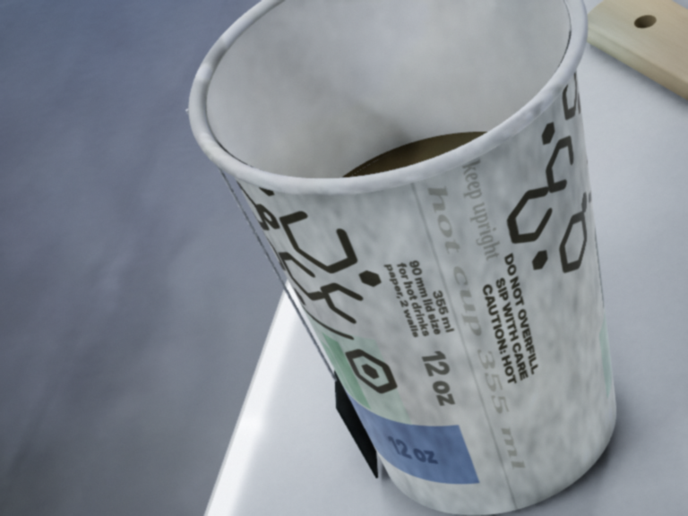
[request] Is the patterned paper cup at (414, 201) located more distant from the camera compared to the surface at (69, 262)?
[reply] No
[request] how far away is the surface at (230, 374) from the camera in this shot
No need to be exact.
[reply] Around 195 cm
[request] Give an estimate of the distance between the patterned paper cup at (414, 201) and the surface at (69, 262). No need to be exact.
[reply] Around 170 cm
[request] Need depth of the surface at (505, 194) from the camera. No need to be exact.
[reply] Around 47 cm
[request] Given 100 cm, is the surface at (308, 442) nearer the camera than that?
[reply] Yes
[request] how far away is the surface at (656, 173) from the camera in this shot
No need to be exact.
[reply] Around 62 cm
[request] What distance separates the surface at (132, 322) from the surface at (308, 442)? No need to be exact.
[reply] Around 148 cm
